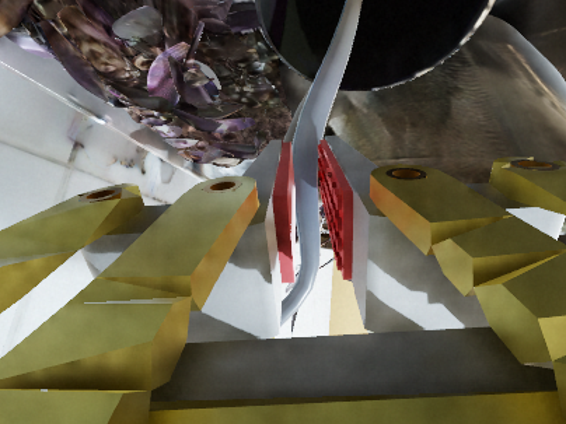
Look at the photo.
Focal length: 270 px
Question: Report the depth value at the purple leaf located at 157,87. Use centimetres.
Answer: roughly 24.3 cm

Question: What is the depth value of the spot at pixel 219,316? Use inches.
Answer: roughly 1.9 in

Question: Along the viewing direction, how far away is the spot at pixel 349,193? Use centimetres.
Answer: roughly 5.2 cm

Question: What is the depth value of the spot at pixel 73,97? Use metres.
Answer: roughly 0.285 m

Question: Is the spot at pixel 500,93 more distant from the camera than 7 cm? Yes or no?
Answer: yes

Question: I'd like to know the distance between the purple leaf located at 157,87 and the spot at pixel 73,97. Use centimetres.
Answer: roughly 10.9 cm

